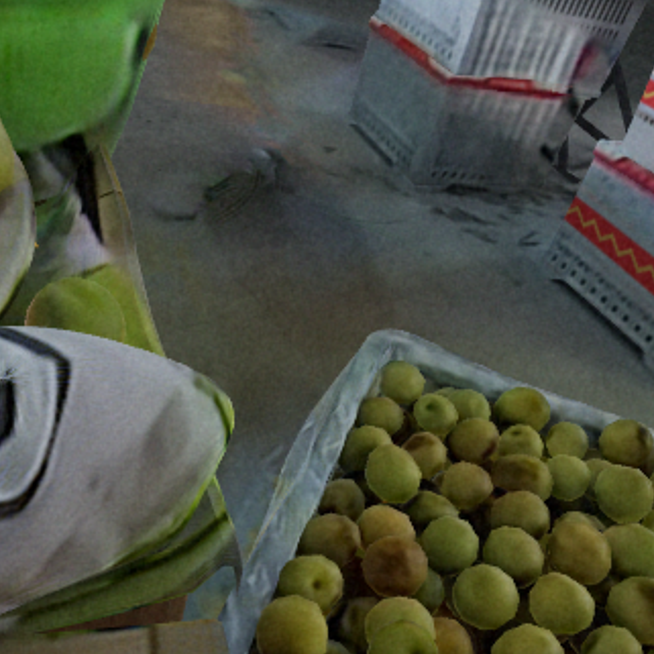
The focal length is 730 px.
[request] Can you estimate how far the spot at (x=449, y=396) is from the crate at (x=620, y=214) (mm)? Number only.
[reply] 808
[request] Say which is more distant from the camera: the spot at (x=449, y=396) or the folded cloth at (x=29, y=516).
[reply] spot at (x=449, y=396)
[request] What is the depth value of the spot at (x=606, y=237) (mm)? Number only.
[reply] 1284
